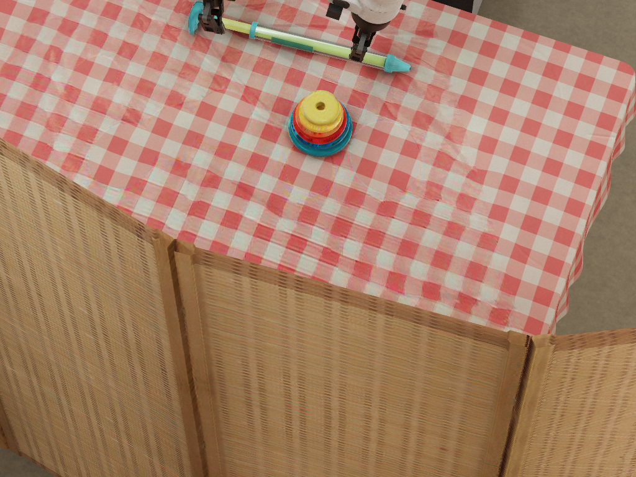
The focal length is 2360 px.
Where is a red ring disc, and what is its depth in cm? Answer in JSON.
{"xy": [298, 131], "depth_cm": 430.7}
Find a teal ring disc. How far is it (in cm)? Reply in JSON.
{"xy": [305, 148], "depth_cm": 432.5}
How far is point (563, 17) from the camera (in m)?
5.255
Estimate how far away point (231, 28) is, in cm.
441.8
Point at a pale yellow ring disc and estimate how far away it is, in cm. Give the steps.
Pixel: (308, 110)
Endpoints: (301, 107), (339, 107)
Size in the image = 339 − 301 = 38 px
Real size ≈ 6.9 cm
Distance = focal length × real size / size in the image = 2360 × 6.9 / 38 = 428.5 cm
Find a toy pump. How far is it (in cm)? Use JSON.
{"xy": [328, 46], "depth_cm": 439.0}
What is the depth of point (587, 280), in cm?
500.8
